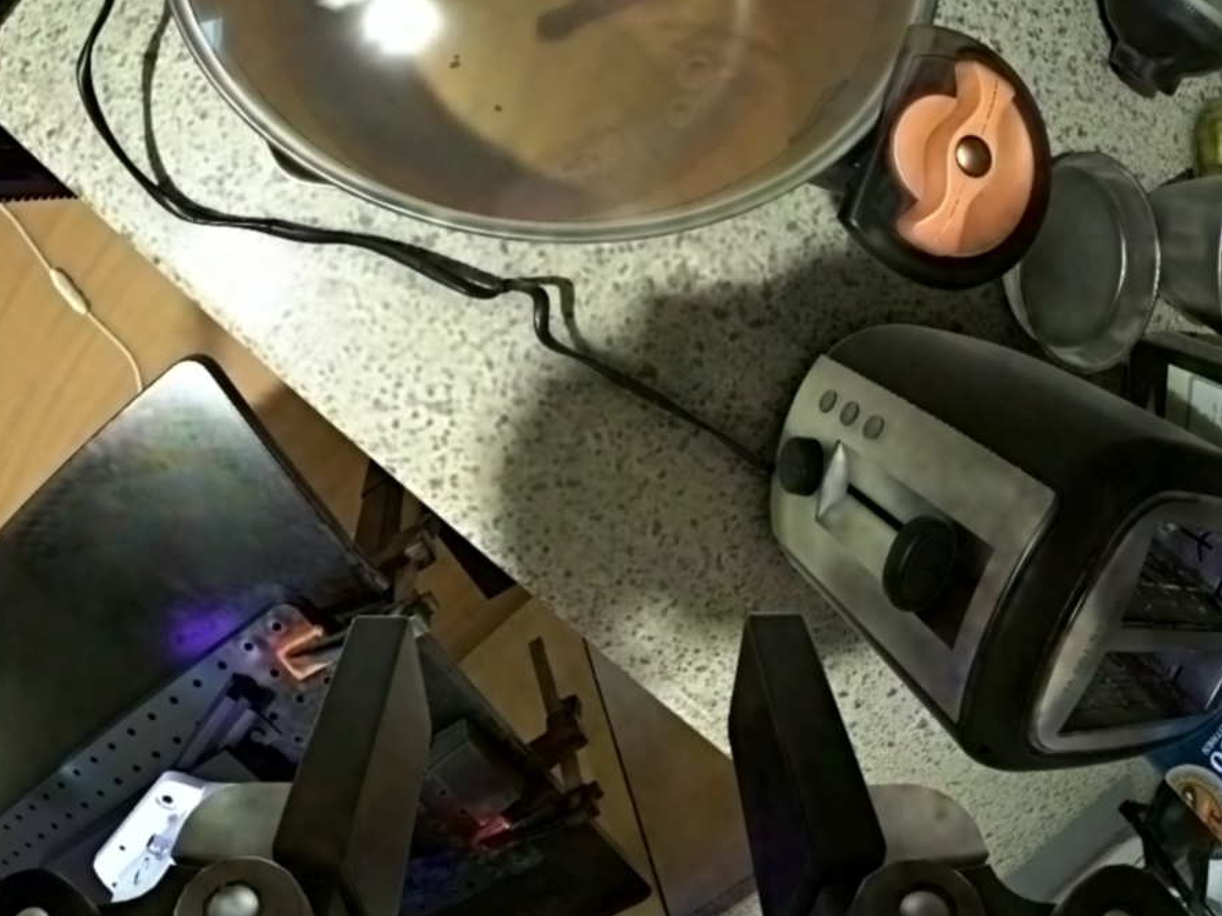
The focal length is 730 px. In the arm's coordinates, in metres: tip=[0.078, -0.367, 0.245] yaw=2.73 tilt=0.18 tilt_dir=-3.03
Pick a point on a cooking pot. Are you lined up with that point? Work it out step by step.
Cooking pot: at (956, 115)
Spot straight below the gripper: (490, 336)
Error right in the image ≈ 0.127 m
Error up in the image ≈ 0.097 m
Image right, in the arm's axes = (cos(yaw), sin(yaw)) = (cos(2.73), sin(2.73)) = (-0.916, 0.400)
Image up, in the arm's axes = (-sin(yaw), cos(yaw)) = (-0.400, -0.916)
Move = error right * image right + error up * image up = 0.127 * (-0.916, 0.400) + 0.097 * (-0.400, -0.916) = (-0.155, -0.038) m
Target = tip + move = (0.078, -0.367) + (-0.155, -0.038) = (-0.077, -0.405) m
Length of the move = sqrt((-0.155)^2 + (-0.038)^2) = 0.160 m
Lined up (within 0.02 m)? 0.160 >= 0.02, so no
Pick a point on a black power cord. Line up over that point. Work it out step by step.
Black power cord: at (385, 249)
Spot straight below the gripper: (490, 336)
Error right in the image ≈ -0.045 m
Error up in the image ≈ 0.045 m
Image right, in the arm's axes = (cos(yaw), sin(yaw)) = (cos(2.73), sin(2.73)) = (-0.916, 0.400)
Image up, in the arm's axes = (-sin(yaw), cos(yaw)) = (-0.400, -0.916)
Move = error right * image right + error up * image up = -0.045 * (-0.916, 0.400) + 0.045 * (-0.400, -0.916) = (0.023, -0.059) m
Target = tip + move = (0.078, -0.367) + (0.023, -0.059) = (0.101, -0.426) m
Length of the move = sqrt(0.023^2 + (-0.059)^2) = 0.063 m
Lined up before moving (within 0.02 m)? 0.063 >= 0.02, so no
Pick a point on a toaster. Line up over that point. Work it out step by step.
Toaster: at (941, 552)
Spot straight below the gripper: (490, 336)
Error right in the image ≈ 0.148 m
Error up in the image ≈ -0.048 m
Image right, in the arm's axes = (cos(yaw), sin(yaw)) = (cos(2.73), sin(2.73)) = (-0.916, 0.400)
Image up, in the arm's axes = (-sin(yaw), cos(yaw)) = (-0.400, -0.916)
Move = error right * image right + error up * image up = 0.148 * (-0.916, 0.400) + (-0.048) * (-0.400, -0.916) = (-0.116, 0.103) m
Target = tip + move = (0.078, -0.367) + (-0.116, 0.103) = (-0.038, -0.264) m
Length of the move = sqrt((-0.116)^2 + 0.103^2) = 0.155 m
Lined up before moving (within 0.02 m)? 0.155 >= 0.02, so no
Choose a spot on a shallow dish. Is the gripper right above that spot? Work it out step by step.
Shallow dish: at (1083, 295)
Spot straight below the gripper: (490, 336)
Error right in the image ≈ 0.355 m
Error up in the image ≈ 0.042 m
Image right, in the arm's axes = (cos(yaw), sin(yaw)) = (cos(2.73), sin(2.73)) = (-0.916, 0.400)
Image up, in the arm's axes = (-sin(yaw), cos(yaw)) = (-0.400, -0.916)
Move = error right * image right + error up * image up = 0.355 * (-0.916, 0.400) + 0.042 * (-0.400, -0.916) = (-0.342, 0.104) m
Target = tip + move = (0.078, -0.367) + (-0.342, 0.104) = (-0.264, -0.263) m
Length of the move = sqrt((-0.342)^2 + 0.104^2) = 0.357 m
Lined up (within 0.02 m)? 0.357 >= 0.02, so no
